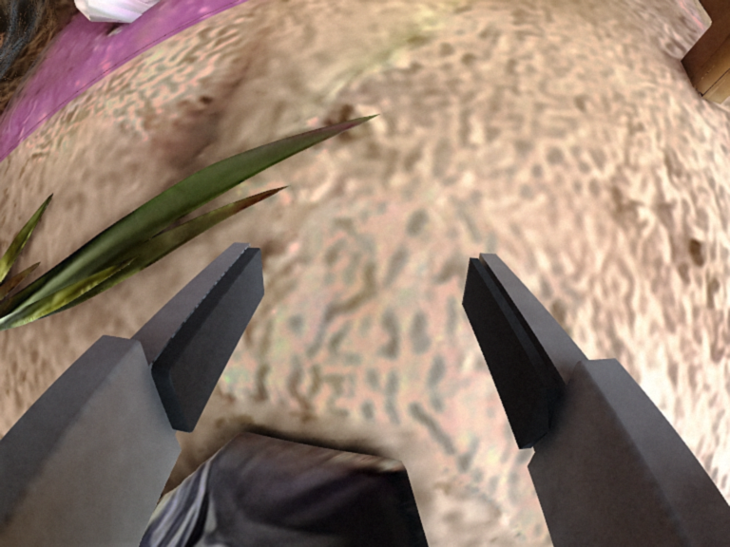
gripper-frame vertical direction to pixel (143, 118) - Up.
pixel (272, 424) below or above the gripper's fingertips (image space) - Below.
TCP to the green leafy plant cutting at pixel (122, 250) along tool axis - 9.6 cm.
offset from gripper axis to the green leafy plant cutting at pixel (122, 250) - Left by 14.8 cm; down by 2.9 cm.
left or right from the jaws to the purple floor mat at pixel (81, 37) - Left.
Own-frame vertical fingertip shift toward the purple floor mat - Up.
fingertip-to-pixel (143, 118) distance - 22.9 cm.
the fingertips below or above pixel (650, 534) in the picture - Above.
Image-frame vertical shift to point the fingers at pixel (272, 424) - Down.
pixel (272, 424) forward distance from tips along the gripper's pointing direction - 5.0 cm.
